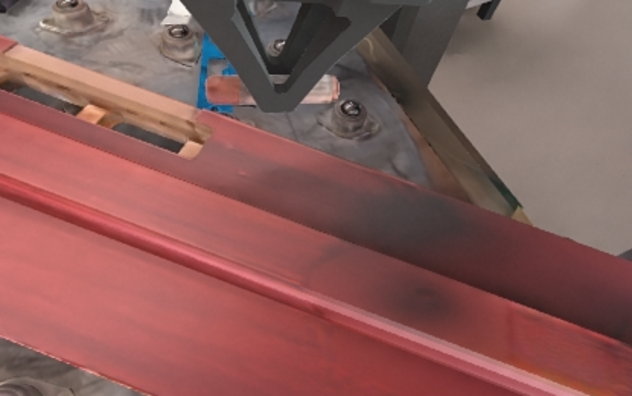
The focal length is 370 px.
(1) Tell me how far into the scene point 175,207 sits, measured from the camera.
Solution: 165 millimetres
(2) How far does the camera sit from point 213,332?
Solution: 151 millimetres
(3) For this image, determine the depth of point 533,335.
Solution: 154 millimetres
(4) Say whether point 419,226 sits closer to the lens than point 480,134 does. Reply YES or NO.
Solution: YES
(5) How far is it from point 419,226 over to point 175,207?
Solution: 116 millimetres
